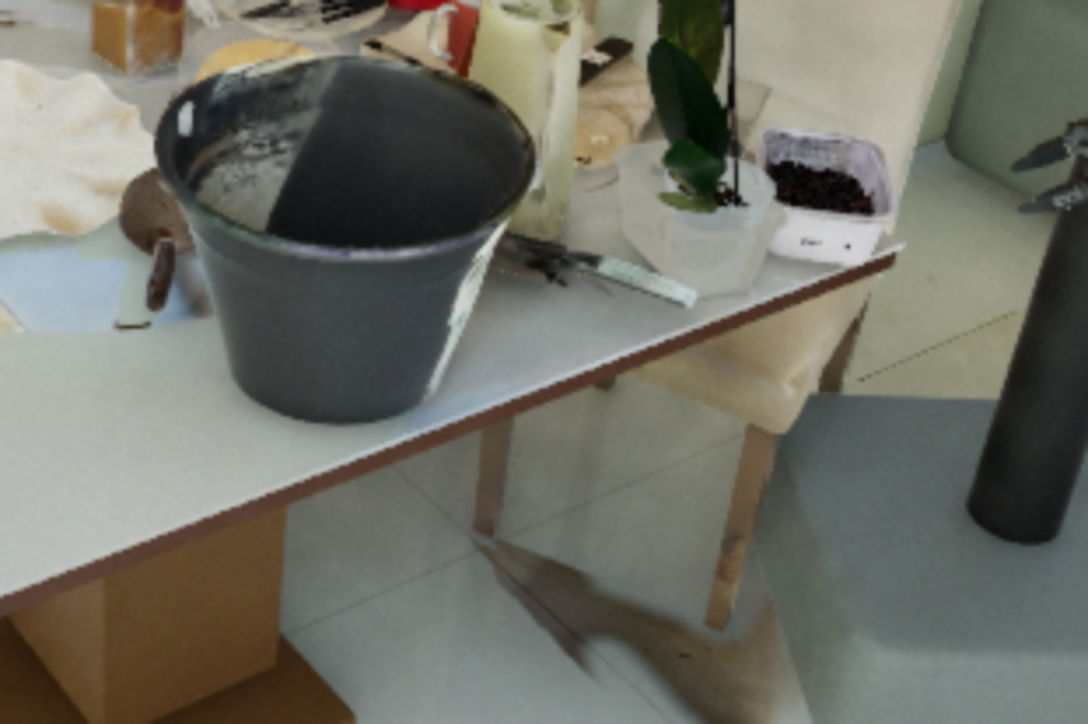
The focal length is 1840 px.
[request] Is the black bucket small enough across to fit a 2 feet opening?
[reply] Yep.
